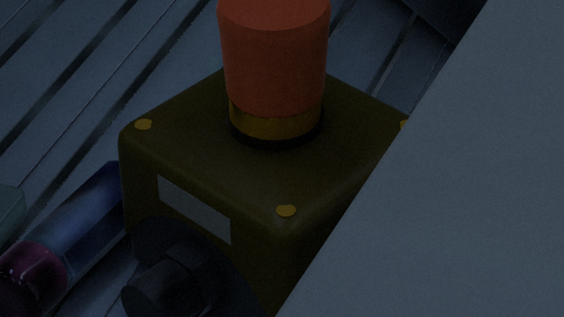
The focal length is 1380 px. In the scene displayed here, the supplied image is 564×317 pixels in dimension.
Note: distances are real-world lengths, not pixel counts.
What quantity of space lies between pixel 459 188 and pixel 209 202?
0.502ft

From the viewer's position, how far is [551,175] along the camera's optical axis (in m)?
0.277

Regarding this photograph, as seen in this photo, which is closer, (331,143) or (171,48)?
(331,143)

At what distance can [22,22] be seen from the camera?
0.592 m

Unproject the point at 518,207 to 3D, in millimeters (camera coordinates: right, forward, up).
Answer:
(46, 269, -10)

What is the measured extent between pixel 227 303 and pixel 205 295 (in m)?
0.013

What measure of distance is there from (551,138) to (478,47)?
36mm

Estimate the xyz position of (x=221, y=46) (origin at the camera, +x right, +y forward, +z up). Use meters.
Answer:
(-0.018, 0.412, 0.034)

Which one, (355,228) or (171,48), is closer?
(355,228)

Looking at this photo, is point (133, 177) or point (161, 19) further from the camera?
point (161, 19)

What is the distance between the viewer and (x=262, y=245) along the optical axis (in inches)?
15.97

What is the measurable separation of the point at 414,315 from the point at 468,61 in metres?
0.083

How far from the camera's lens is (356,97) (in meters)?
0.447

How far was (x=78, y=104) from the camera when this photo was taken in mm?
545

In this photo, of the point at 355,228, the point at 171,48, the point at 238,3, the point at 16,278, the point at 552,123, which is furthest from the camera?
the point at 171,48

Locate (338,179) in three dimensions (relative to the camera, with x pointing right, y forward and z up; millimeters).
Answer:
(17, 415, -6)

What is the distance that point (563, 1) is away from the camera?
0.330m

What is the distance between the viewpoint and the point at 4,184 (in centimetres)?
50.7

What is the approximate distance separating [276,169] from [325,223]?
2.3 cm

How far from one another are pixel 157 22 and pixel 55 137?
0.087m

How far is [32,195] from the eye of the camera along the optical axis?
1.644 ft

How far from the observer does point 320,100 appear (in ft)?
1.405

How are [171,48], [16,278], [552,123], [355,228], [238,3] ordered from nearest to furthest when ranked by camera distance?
[355,228], [552,123], [238,3], [16,278], [171,48]
